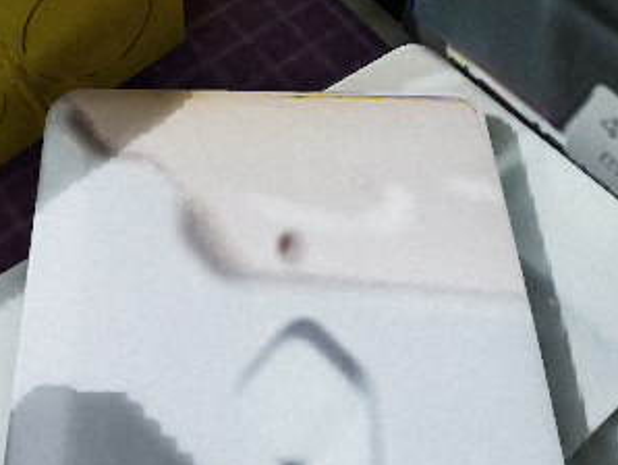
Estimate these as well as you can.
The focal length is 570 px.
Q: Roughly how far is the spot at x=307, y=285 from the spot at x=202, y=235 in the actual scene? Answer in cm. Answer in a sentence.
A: A string stretched from the spot at x=307, y=285 to the spot at x=202, y=235 would measure 1.8 cm.
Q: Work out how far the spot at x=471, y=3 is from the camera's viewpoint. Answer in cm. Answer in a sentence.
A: The spot at x=471, y=3 has a depth from the camera of 10.0 cm.
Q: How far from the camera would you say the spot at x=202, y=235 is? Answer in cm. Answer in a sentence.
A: Relative to the camera, the spot at x=202, y=235 sits at a depth of 8.5 cm.
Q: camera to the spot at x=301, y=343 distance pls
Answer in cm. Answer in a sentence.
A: The spot at x=301, y=343 lies at roughly 8.0 cm from the camera.
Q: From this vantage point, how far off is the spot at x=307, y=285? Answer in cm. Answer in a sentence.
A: The distance from the camera to the spot at x=307, y=285 is 8.3 cm.
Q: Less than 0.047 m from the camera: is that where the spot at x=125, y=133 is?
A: no
